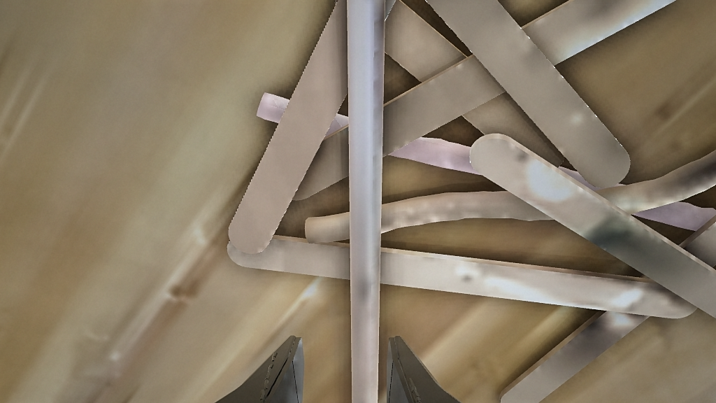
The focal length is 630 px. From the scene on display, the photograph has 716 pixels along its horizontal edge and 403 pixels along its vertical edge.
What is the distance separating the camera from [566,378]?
0.168 meters

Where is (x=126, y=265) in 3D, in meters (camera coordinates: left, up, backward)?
(0.060, -0.017, -0.162)

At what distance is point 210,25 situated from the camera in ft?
0.434

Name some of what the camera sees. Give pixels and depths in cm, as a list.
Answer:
- popsicle stick (292,159): 13.4 cm
- long thin rod (362,262): 14.1 cm

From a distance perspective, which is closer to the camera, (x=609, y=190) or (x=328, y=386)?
(x=609, y=190)

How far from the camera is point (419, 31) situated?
0.127 metres

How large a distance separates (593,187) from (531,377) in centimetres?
5.9

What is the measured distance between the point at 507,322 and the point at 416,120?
2.57 inches

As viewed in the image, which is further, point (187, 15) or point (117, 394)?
point (117, 394)

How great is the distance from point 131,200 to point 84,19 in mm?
43

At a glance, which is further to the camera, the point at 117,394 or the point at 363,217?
the point at 117,394

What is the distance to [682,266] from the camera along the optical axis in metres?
0.138

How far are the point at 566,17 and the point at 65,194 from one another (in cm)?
12.1

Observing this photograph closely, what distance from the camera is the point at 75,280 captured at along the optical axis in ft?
0.542

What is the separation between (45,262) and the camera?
0.163 metres

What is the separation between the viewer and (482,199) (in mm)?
141

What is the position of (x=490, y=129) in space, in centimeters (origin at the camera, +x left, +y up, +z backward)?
(-2.8, 1.5, -13.3)

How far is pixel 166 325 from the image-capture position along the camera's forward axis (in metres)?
0.171
